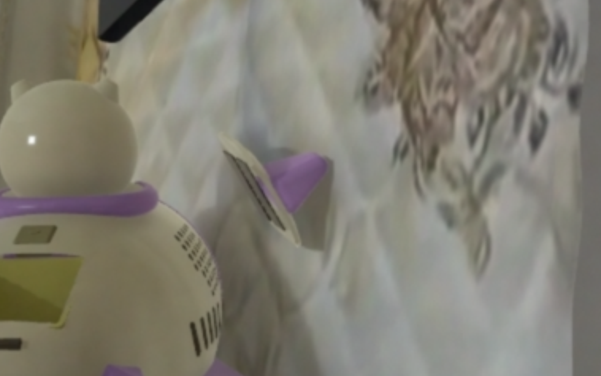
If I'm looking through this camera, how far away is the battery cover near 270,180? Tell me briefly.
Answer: Close to 0.347 metres.
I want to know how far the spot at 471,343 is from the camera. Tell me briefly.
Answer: Approximately 0.284 metres.
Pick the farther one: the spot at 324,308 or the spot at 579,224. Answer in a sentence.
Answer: The spot at 324,308, it's more distant.
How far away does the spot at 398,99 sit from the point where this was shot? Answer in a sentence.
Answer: It's 0.328 metres away.
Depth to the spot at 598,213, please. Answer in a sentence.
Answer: The depth is 0.270 metres.
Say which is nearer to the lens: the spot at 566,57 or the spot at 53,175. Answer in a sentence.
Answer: The nearer one is the spot at 566,57.
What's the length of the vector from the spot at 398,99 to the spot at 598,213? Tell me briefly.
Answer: Estimated: 0.077 metres.
